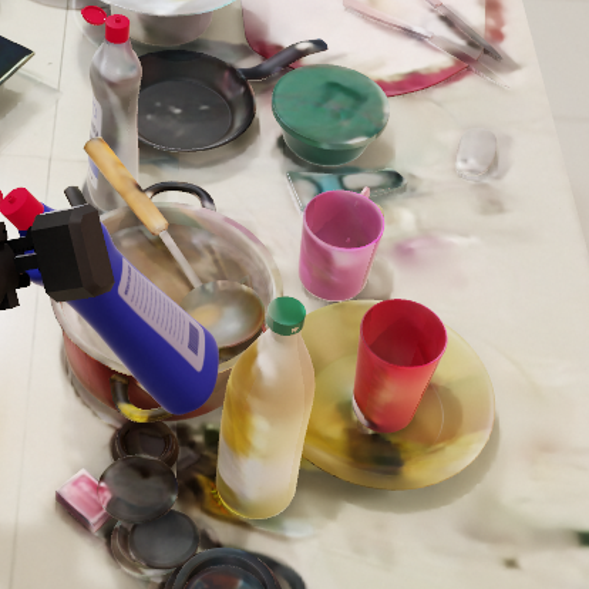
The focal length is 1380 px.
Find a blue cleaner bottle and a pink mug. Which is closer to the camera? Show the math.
Blue cleaner bottle: at (161, 329), depth ≈ 108.8 cm
Pink mug: at (350, 246), depth ≈ 151.6 cm
Depths: 108.8 < 151.6
Closer to the camera: blue cleaner bottle
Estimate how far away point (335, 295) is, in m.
1.470
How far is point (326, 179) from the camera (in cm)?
159.4
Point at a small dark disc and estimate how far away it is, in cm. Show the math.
Pixel: (141, 477)
Opposite edges: (97, 489), (177, 489)
Size in pixels = 177 - 97 = 80 px
Real size ≈ 7.4 cm
Depth = focal length × real size / size in pixels = 1380 × 7.4 / 80 = 127.7 cm
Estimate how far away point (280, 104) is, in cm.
159.9
